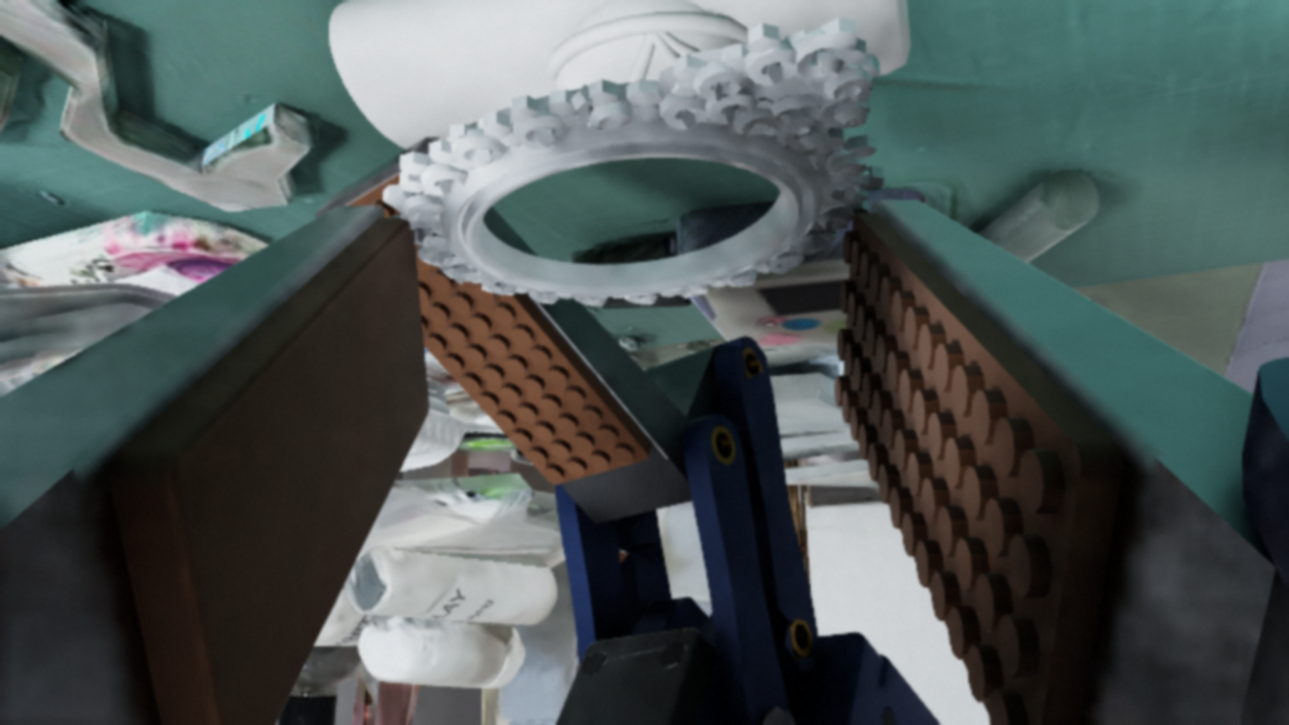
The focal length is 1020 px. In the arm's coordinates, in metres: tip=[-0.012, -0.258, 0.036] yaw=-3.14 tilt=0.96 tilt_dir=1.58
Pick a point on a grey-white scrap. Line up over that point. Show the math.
Grey-white scrap: at (52, 41)
Going straight down, the gripper lands at: (627, 37)
Gap right in the image ≈ -0.073 m
Gap up in the image ≈ -0.019 m
Image right, in the arm's axes = (cos(yaw), sin(yaw)) = (cos(-3.14), sin(-3.14)) = (-1.000, -0.002)
Image up, in the arm's axes = (-sin(yaw), cos(yaw)) = (0.002, -1.000)
Move = gap right × image right + gap up × image up = -0.073 × (-1.000, -0.002) + (-0.019) × (0.002, -1.000) = (0.073, 0.019) m
Target = tip + move = (-0.012, -0.258) + (0.073, 0.019) = (0.061, -0.239) m
Length of the move = √(0.073² + 0.019²) = 0.075 m
Lined up already (within 0.02 m)? 0.075 ≥ 0.02, so no
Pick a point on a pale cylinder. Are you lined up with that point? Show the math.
Pale cylinder: at (1036, 213)
Going straight down, the gripper lands at: (627, 37)
Gap right in the image ≈ 0.072 m
Gap up in the image ≈ -0.072 m
Image right, in the arm's axes = (cos(yaw), sin(yaw)) = (cos(-3.14), sin(-3.14)) = (-1.000, -0.002)
Image up, in the arm's axes = (-sin(yaw), cos(yaw)) = (0.002, -1.000)
Move = gap right × image right + gap up × image up = 0.072 × (-1.000, -0.002) + (-0.072) × (0.002, -1.000) = (-0.072, 0.072) m
Target = tip + move = (-0.012, -0.258) + (-0.072, 0.072) = (-0.084, -0.186) m
Length of the move = √((-0.072)² + 0.072²) = 0.102 m
Lined up (within 0.02 m)? 0.102 ≥ 0.02, so no
